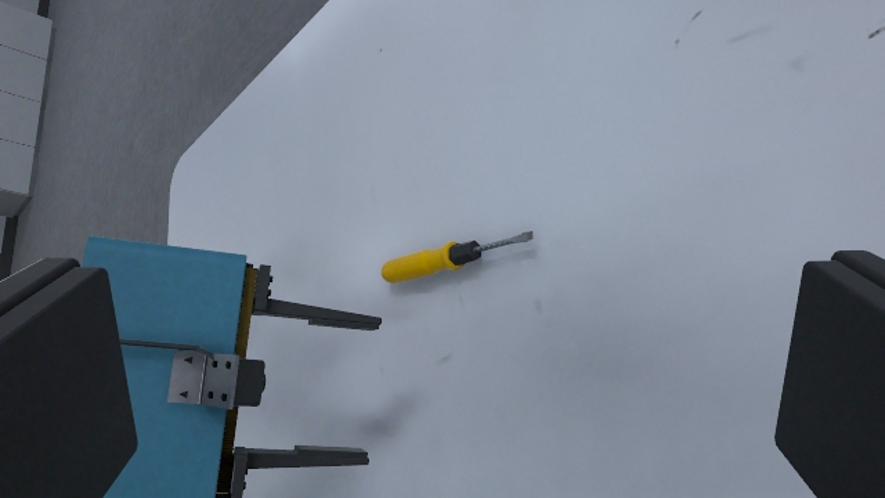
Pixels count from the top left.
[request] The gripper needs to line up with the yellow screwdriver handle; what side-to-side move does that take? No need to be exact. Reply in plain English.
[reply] Should be 0.03 metres left.
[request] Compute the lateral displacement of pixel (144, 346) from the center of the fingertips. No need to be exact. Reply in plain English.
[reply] 0.16 metres left, more or less.
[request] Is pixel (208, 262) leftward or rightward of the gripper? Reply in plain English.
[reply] Should be left.
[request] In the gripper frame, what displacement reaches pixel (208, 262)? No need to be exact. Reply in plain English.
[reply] Move the gripper 0.13 metres left, 0.09 metres down and 0.29 metres forward.
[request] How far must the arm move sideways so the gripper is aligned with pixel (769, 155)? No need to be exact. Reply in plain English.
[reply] For pixel (769, 155): 0.15 metres right.
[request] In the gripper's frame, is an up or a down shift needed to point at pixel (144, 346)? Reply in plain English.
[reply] For pointing at pixel (144, 346), the required vertical shift in the tool frame is down.
